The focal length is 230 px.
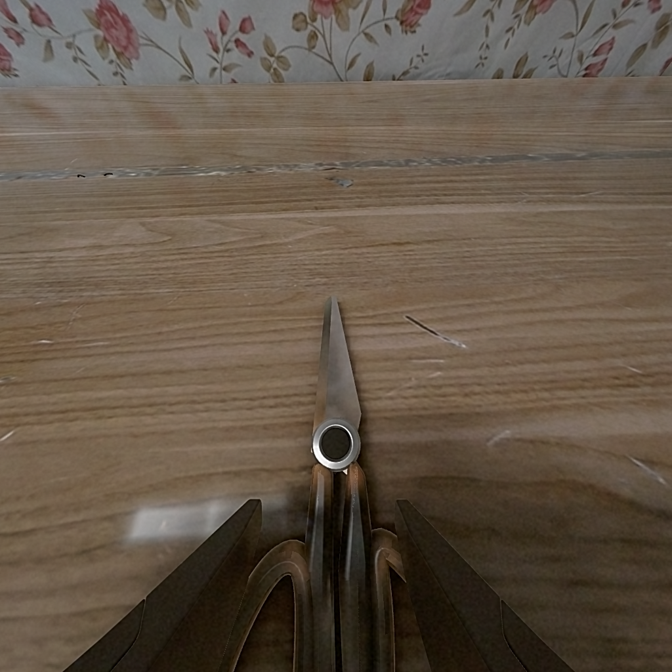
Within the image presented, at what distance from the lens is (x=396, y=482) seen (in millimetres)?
100

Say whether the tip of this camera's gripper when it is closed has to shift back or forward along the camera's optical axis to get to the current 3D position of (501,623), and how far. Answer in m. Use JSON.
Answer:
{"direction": "back", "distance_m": 0.038}

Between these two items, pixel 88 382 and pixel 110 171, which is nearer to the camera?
pixel 88 382

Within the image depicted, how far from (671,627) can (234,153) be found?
411mm

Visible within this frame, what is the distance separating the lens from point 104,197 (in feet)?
0.676

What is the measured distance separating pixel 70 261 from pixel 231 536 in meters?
0.225

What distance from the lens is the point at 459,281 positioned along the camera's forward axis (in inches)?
6.17

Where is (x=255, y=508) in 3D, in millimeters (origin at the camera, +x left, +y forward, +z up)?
(26, 74, -56)

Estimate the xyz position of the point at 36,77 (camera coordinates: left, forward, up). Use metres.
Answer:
(0.457, 0.346, 0.394)

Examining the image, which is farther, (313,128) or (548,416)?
(313,128)

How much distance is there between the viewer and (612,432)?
0.110 meters

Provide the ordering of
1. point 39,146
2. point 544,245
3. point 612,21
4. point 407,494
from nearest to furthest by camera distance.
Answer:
point 407,494 → point 544,245 → point 39,146 → point 612,21

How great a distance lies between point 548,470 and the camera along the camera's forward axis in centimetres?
10.2

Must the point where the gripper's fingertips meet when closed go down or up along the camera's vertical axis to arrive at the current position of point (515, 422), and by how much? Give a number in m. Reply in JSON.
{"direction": "up", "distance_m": 0.020}

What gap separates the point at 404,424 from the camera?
112 mm

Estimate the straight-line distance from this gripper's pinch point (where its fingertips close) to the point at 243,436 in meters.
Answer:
0.053

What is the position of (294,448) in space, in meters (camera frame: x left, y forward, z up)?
(0.020, 0.106, -0.053)

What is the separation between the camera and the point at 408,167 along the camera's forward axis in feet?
0.760

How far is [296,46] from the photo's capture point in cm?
33.7

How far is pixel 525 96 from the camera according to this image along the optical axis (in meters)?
0.329

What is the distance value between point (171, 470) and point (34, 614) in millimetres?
55

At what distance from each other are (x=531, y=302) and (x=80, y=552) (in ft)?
0.847

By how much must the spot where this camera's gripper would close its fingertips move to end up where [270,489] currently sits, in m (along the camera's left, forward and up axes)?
(0.026, 0.019, -0.004)

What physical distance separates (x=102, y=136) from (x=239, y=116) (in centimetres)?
16.0

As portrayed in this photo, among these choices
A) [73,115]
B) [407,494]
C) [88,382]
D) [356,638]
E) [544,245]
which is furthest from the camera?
[73,115]

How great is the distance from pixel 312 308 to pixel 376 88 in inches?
16.38
